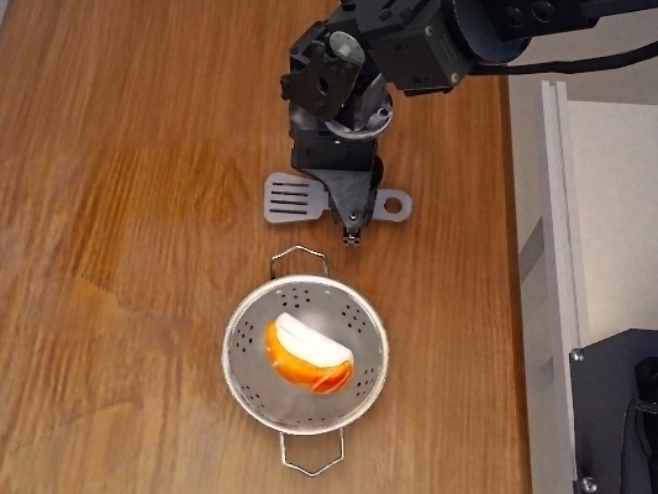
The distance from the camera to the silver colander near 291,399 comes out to 46 centimeters.
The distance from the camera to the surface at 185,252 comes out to 51 centimeters.
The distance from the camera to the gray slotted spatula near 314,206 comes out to 51 centimeters.
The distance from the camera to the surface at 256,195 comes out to 53 centimeters.
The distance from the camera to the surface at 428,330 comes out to 49 centimeters.
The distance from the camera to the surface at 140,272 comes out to 50 centimeters.
